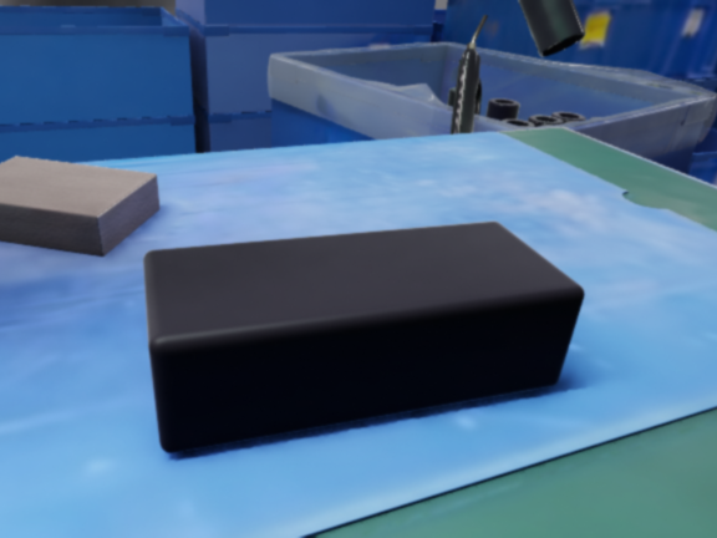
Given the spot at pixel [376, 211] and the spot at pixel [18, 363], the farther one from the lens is the spot at pixel [376, 211].
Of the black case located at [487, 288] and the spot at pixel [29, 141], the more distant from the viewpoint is the spot at pixel [29, 141].
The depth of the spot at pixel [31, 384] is 220 millimeters.
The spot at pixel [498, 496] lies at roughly 196 millimeters from the camera.
